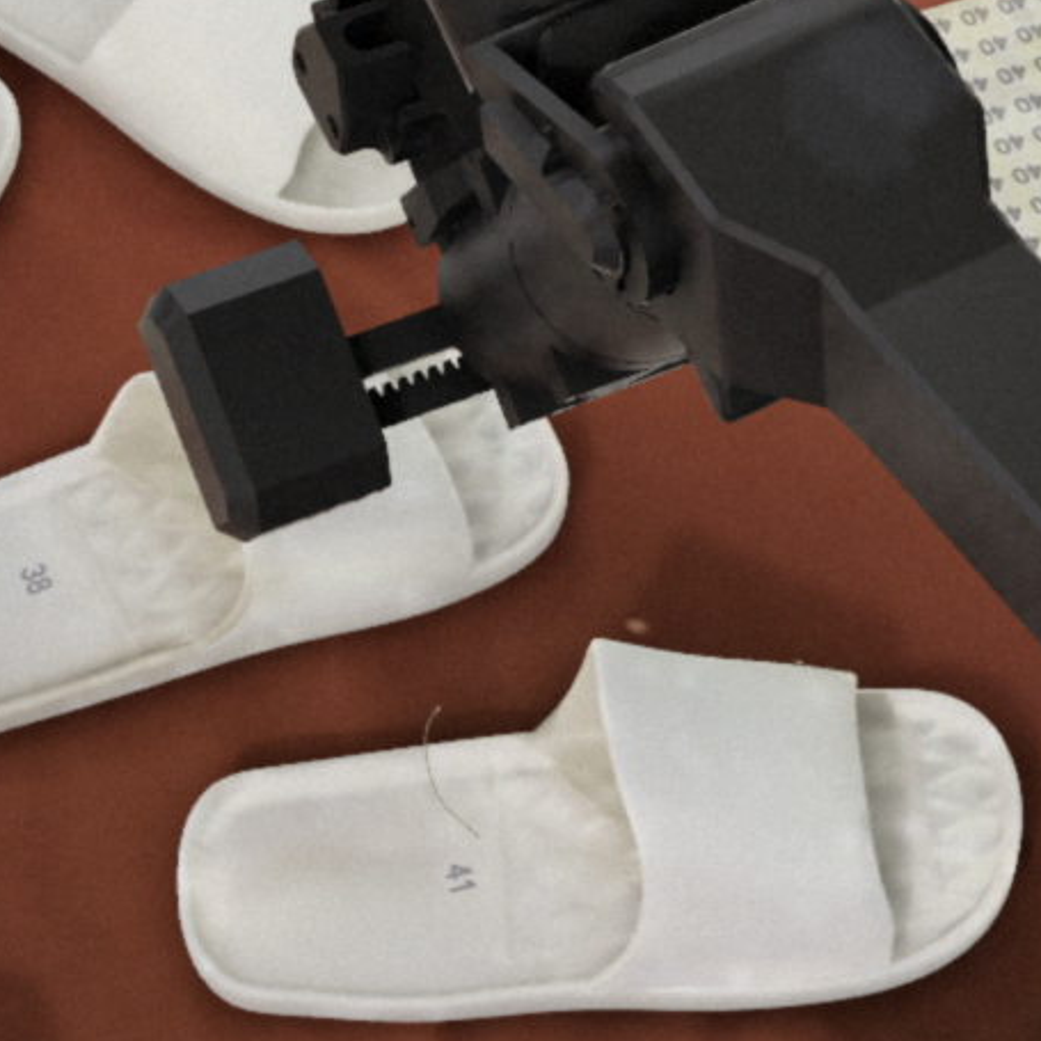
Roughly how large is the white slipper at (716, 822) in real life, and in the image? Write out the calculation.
Physical size ~ 24.3 cm
Edge pixels: (180, 842), (1022, 811)
Size in the image = sqrt((1022 - 180)**2 + (842 - 811)**2) = 843 px
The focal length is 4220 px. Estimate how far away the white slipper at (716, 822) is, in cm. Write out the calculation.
Depth = focal length * physical size / size in the image = 4220 * 24.3 / 843 = 121.6 cm
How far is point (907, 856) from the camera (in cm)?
121.4
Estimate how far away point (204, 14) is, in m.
1.367
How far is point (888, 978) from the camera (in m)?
1.188
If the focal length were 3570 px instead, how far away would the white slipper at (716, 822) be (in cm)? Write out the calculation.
Depth = focal length * physical size / size in the image = 3570 * 24.3 / 843 = 102.9 cm
